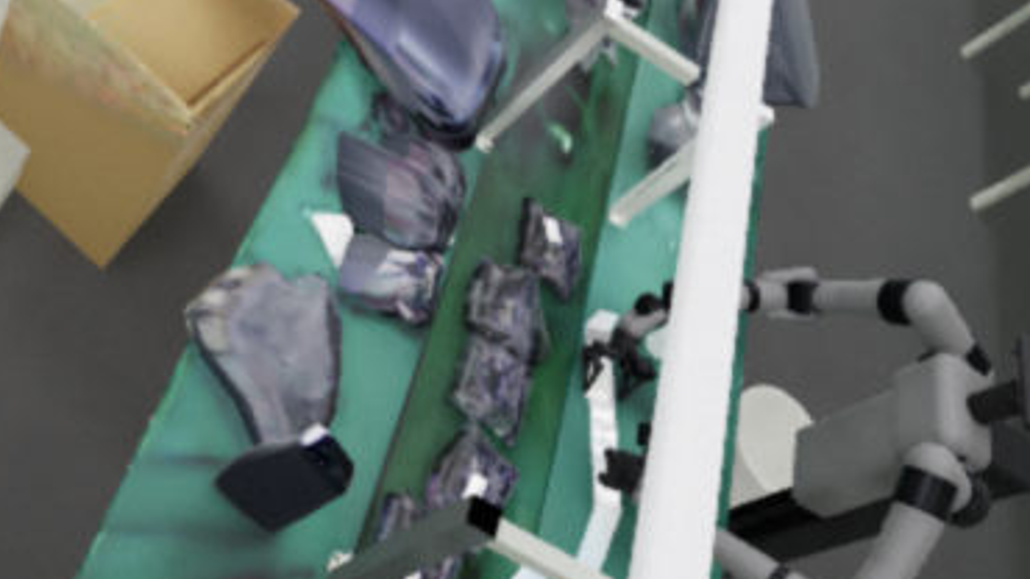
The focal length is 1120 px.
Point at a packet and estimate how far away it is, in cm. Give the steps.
Location: (494, 285)
Endpoints: (467, 283), (545, 326)
Span in pixels = sqrt((545 - 467)**2 + (326 - 283)**2) = 89 px
Physical span ~ 18.6 cm
Depth = focal length * physical span / span in pixels = 1120 * 18.6 / 89 = 234.1 cm
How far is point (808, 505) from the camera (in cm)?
219.5
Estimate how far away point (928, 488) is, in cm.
180.1
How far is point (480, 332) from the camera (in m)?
2.185
